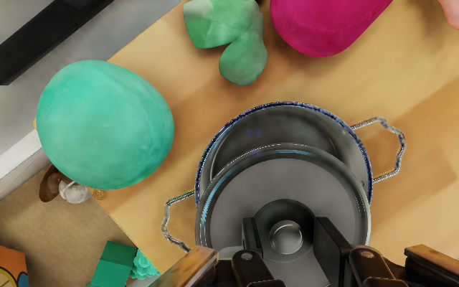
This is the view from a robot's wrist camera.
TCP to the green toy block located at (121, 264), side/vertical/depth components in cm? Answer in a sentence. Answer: Travel 12.9 cm to the left, 8.6 cm down and 11.2 cm forward.
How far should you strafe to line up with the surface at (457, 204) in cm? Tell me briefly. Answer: Looks like 12.7 cm to the right.
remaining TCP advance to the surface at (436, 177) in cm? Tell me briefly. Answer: About 3.8 cm, forward only.
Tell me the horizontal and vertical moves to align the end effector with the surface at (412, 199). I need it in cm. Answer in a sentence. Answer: Correction is 9.5 cm to the right and 0.3 cm up.
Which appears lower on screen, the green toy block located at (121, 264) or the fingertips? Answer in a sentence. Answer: In the image, the green toy block located at (121, 264) appears lower than the fingertips.
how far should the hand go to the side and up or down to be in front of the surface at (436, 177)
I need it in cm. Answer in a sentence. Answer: Shift 11.0 cm to the right and 1.8 cm up.
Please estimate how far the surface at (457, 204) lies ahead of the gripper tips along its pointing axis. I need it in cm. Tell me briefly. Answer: Estimated 3.8 cm.
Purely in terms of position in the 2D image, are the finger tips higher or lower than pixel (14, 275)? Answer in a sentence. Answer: In the 2D image, the finger tips appear higher than pixel (14, 275).
